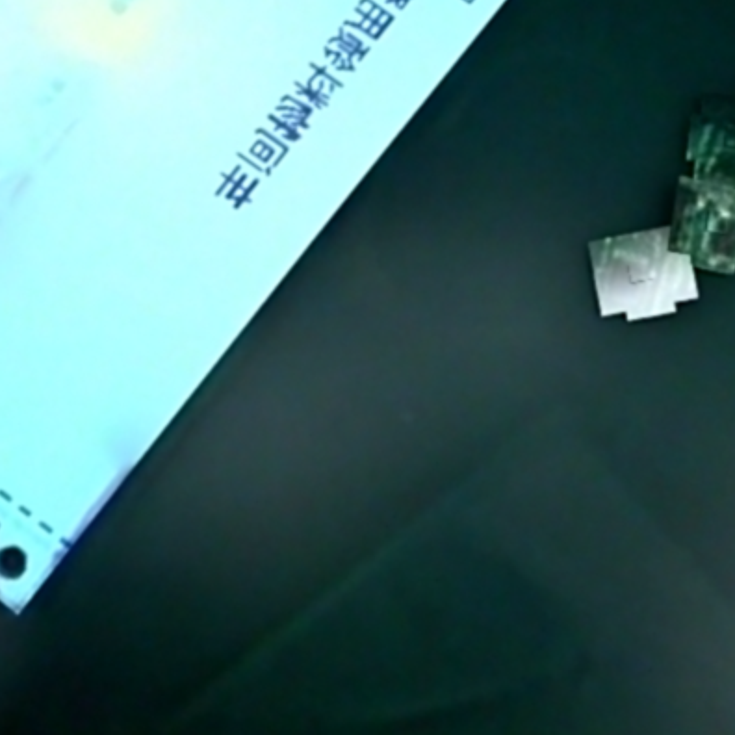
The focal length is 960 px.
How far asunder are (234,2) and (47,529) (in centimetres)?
9.5

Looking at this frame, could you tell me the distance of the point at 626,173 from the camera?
166mm

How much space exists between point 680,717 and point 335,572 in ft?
0.203

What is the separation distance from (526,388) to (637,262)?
2.8cm

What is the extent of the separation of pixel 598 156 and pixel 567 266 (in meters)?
0.020

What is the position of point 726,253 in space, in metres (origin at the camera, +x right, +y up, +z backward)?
(0.061, 0.019, -0.159)

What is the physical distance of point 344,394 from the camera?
6.45 inches

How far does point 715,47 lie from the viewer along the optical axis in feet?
0.550

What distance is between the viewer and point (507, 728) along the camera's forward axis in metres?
0.153

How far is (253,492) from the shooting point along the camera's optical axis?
16.3 cm

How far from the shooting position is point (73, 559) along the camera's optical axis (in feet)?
0.537

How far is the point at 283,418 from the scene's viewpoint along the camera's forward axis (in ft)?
0.539

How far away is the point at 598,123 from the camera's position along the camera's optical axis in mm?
167

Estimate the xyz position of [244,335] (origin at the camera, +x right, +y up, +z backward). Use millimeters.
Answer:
(-21, 5, -167)

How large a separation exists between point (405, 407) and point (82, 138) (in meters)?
0.072

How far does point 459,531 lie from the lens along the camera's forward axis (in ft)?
0.520

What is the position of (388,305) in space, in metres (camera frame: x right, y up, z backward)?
(0.004, 0.010, -0.166)

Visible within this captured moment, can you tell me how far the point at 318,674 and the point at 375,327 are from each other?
59 mm
